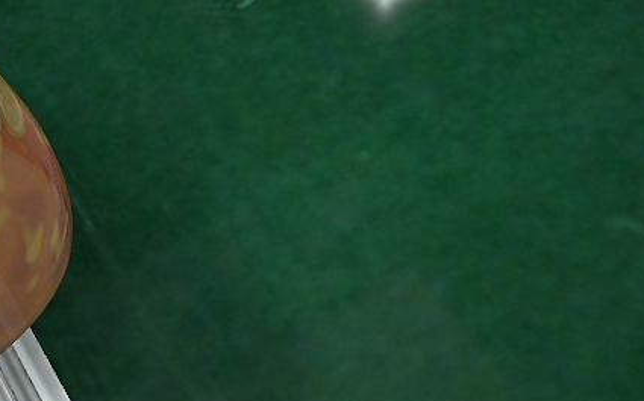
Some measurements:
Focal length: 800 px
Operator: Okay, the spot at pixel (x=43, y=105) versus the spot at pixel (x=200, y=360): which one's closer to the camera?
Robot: The spot at pixel (x=200, y=360) is closest.
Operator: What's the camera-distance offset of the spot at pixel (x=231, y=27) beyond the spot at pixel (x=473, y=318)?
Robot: Looks like 5.6 cm.
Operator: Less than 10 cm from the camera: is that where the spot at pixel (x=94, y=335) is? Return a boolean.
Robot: false
